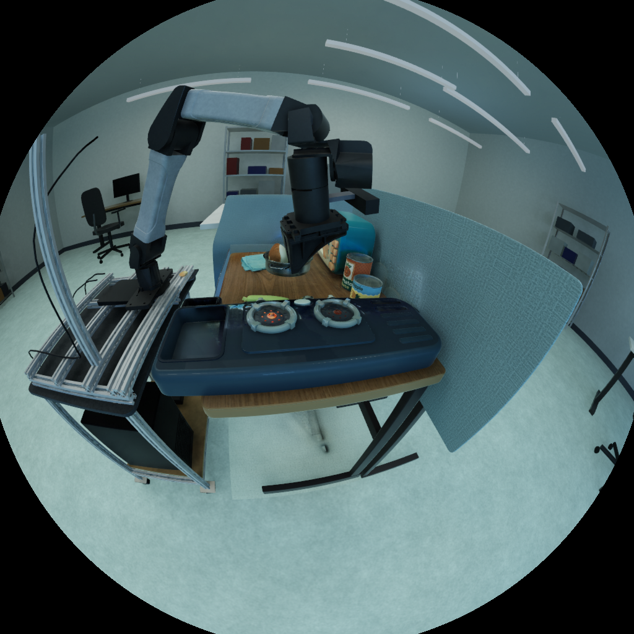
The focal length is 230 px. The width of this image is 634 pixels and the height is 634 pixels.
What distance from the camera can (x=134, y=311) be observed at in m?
0.405

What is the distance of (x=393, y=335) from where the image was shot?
0.360 m

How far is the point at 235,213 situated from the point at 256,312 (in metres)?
0.655

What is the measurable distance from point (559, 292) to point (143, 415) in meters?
0.806

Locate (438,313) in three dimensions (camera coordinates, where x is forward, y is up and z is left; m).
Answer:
(0.390, 0.006, -0.229)

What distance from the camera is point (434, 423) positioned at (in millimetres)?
392

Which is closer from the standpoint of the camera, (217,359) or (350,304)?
(217,359)

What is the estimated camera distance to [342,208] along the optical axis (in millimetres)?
945

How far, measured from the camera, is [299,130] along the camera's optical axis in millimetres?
227

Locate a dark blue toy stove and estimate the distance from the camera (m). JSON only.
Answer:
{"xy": [391, 328], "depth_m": 0.375}

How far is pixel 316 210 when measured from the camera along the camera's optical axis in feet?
1.031

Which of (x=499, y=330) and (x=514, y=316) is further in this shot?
(x=499, y=330)

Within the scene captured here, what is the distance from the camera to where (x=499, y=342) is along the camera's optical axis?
25.7cm

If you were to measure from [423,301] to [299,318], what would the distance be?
0.256m

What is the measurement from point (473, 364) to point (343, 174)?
0.347 metres

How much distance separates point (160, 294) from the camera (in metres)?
0.457

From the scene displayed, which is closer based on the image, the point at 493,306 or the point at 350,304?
the point at 493,306

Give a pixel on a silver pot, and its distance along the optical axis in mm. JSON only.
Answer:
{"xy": [272, 269], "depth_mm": 415}

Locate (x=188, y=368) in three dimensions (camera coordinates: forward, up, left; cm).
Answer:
(25.8, -6.6, 16.5)
